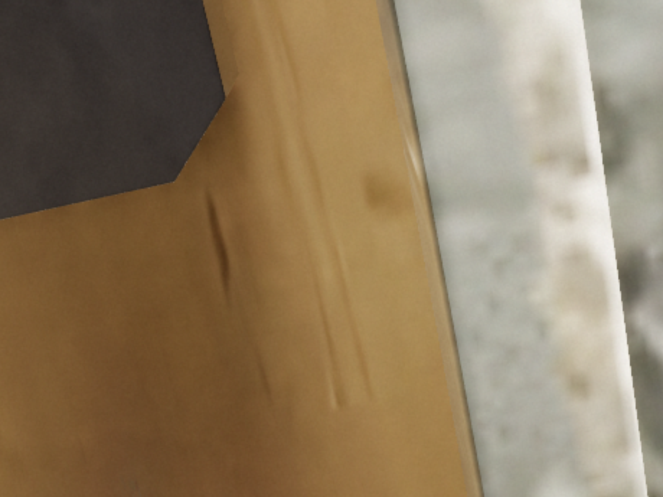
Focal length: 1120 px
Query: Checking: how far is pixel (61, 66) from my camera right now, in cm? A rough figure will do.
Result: The depth is 96 centimeters.
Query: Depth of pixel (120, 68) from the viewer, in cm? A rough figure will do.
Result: Close to 96 centimeters.
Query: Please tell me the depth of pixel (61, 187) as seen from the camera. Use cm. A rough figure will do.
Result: Pixel (61, 187) sits about 98 centimeters away.
